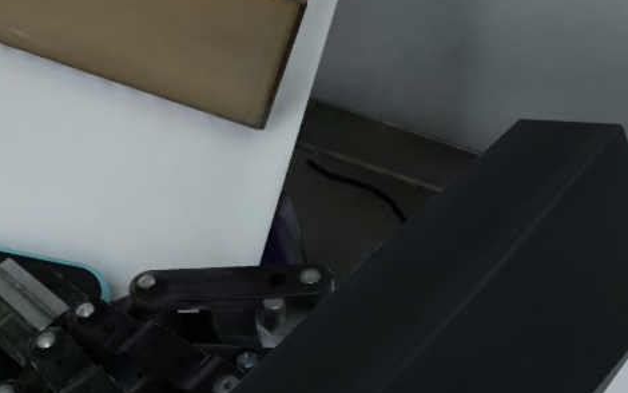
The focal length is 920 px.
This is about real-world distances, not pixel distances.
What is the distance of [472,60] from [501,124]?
0.12 metres

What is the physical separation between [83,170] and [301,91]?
0.10 m

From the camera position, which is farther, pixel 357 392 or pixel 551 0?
pixel 551 0

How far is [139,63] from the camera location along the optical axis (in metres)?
0.34

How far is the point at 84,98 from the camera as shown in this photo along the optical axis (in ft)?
1.14

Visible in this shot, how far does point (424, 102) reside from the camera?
3.696 ft

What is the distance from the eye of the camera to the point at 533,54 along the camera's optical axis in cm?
101.3

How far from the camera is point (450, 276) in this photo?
13.4 cm

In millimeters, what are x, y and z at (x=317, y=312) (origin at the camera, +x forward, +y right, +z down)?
(138, 0, 17)

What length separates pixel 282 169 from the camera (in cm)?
35.4

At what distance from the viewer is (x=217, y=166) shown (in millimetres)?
348

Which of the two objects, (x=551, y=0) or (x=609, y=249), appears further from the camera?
(x=551, y=0)

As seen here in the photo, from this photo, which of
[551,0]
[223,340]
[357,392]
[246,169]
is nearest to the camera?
[357,392]

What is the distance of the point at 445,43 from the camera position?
40.54 inches

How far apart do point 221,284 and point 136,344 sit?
0.03m

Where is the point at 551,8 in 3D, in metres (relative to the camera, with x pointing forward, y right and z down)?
(0.951, 0.242, -0.192)

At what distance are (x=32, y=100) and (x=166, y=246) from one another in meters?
0.08

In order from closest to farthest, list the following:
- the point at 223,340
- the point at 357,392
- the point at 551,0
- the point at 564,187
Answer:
1. the point at 357,392
2. the point at 564,187
3. the point at 223,340
4. the point at 551,0

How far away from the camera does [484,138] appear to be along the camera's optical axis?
1.16m

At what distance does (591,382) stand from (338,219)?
1.06m

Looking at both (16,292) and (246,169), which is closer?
(16,292)

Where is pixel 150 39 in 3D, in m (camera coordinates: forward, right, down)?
(0.324, -0.059, -0.056)

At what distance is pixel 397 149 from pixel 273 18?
914 mm
